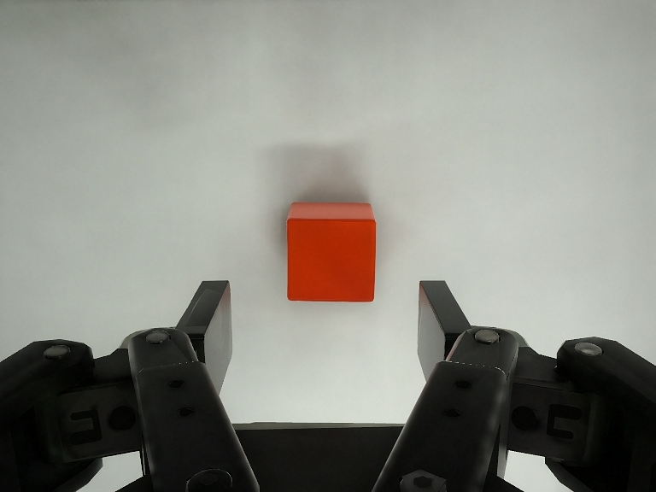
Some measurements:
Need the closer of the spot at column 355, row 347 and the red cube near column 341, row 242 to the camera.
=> red cube near column 341, row 242
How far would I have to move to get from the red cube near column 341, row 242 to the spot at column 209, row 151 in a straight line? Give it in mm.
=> 62
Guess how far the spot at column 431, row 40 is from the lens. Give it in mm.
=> 228
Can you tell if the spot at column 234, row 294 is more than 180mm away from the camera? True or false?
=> true
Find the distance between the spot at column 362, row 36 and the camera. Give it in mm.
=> 227
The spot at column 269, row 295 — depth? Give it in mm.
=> 253
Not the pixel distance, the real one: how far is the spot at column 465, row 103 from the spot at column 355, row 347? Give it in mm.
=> 102
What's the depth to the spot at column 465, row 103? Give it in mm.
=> 233
